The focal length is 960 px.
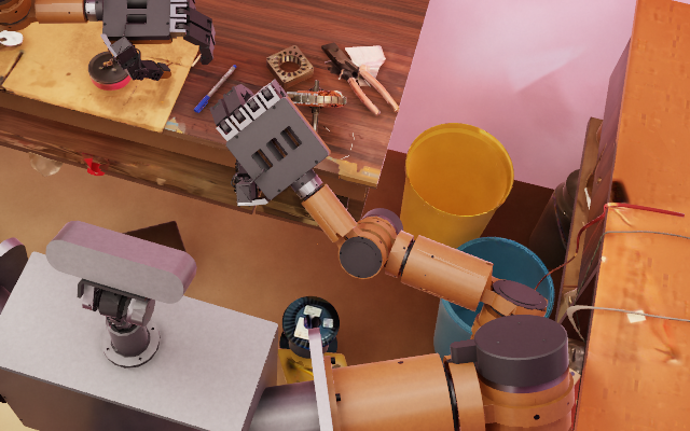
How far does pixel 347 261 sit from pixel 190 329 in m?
0.422

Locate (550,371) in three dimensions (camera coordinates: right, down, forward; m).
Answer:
(0.261, 0.198, 1.218)

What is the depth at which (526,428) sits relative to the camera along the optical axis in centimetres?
124.1

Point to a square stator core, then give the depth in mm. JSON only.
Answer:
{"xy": [286, 82], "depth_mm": 1970}

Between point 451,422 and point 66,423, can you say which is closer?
point 451,422

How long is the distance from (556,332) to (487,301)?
306 millimetres

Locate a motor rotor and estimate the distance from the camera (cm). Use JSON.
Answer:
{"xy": [326, 99], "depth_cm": 184.6}

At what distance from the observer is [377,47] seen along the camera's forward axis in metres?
2.049

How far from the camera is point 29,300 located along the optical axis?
1208 mm

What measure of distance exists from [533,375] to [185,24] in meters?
0.889

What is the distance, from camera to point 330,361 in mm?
1258

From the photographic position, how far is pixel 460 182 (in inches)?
102.52

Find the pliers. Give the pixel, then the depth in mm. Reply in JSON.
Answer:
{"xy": [345, 67], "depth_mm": 2011}

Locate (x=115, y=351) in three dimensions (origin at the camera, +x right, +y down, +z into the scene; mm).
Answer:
(-281, 167, 1174)

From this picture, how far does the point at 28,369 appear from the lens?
3.819 ft

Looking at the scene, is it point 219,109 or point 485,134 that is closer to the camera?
point 219,109

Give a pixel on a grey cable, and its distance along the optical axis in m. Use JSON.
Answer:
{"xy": [569, 311], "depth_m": 1.773}

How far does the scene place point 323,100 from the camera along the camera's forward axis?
6.056 feet

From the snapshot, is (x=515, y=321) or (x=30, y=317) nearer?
(x=30, y=317)

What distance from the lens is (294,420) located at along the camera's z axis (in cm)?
122.9

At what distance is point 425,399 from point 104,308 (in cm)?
42.2
